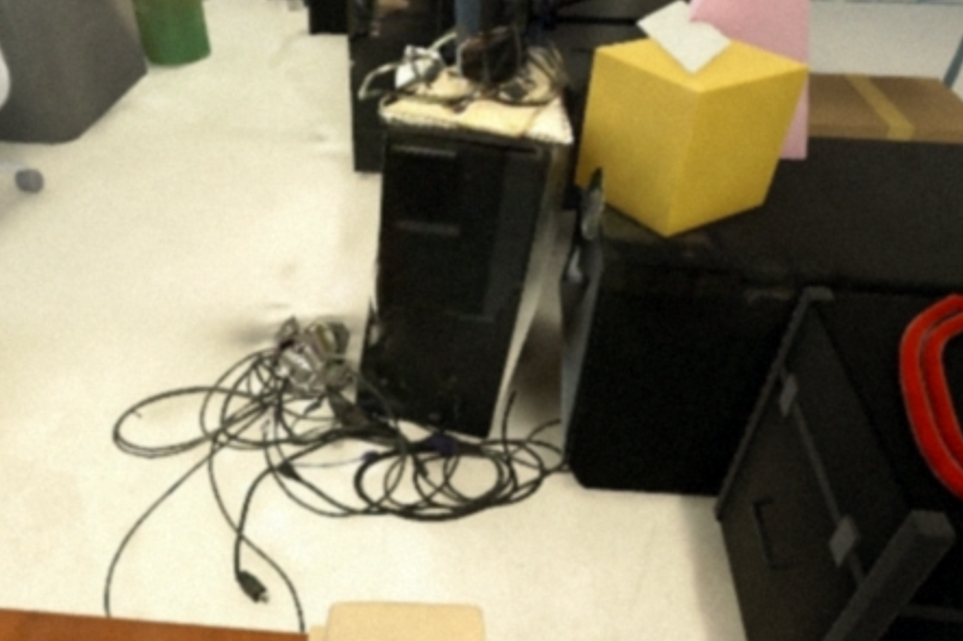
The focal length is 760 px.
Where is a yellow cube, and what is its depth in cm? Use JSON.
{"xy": [707, 101], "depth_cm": 89.2}
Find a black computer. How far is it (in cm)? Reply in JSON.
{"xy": [518, 142], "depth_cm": 97.0}
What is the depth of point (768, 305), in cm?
96.0
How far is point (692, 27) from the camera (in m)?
1.060
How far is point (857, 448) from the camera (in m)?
0.763
